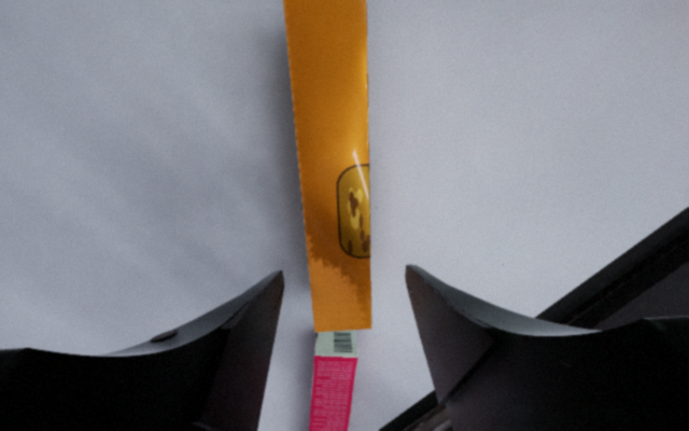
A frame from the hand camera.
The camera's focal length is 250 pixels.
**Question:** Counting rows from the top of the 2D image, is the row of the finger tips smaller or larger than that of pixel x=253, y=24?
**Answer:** larger

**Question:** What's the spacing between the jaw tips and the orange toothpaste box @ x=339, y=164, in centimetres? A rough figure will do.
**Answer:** 6 centimeters

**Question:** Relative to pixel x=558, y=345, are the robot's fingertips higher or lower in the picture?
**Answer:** higher

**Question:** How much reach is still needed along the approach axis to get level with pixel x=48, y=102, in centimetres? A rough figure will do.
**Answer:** 10 centimeters

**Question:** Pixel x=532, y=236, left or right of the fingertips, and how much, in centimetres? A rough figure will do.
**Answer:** 15 centimeters to the right

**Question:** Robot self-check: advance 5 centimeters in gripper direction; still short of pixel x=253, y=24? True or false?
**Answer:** true

